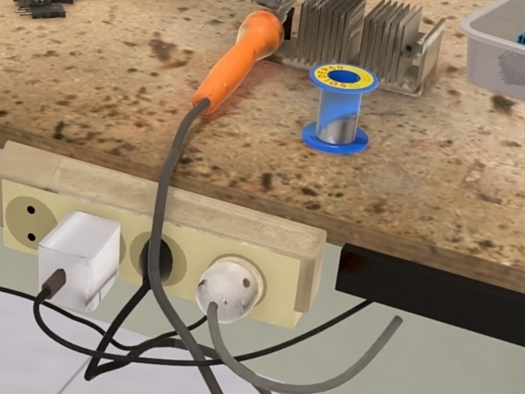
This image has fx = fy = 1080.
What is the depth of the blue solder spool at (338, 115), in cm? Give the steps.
Real size ≈ 5.8 cm
Endpoints: (334, 152), (345, 63)
Size in pixels = √((345 - 334)² + (152 - 63)²) = 90 px
Depth = focal length × real size / size in pixels = 1080 × 5.8 / 90 = 69.6 cm
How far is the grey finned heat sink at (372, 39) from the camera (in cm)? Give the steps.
Real size ≈ 10.0 cm
Endpoints: (299, 22), (438, 56)
Size in pixels = √((438 - 299)² + (56 - 22)²) = 143 px
Depth = focal length × real size / size in pixels = 1080 × 10.0 / 143 = 75.5 cm
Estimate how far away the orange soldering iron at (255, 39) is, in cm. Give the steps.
Real size ≈ 2.9 cm
Endpoints: (240, 24), (270, 54)
Size in pixels = √((270 - 240)² + (54 - 24)²) = 42 px
Depth = focal length × real size / size in pixels = 1080 × 2.9 / 42 = 74.6 cm
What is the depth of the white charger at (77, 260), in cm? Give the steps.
Real size ≈ 5.6 cm
Endpoints: (65, 306), (91, 213)
Size in pixels = √((91 - 65)² + (306 - 213)²) = 97 px
Depth = focal length × real size / size in pixels = 1080 × 5.6 / 97 = 62.4 cm
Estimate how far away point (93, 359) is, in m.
0.597
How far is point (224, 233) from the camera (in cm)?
59.5
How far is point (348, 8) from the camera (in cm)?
75.5
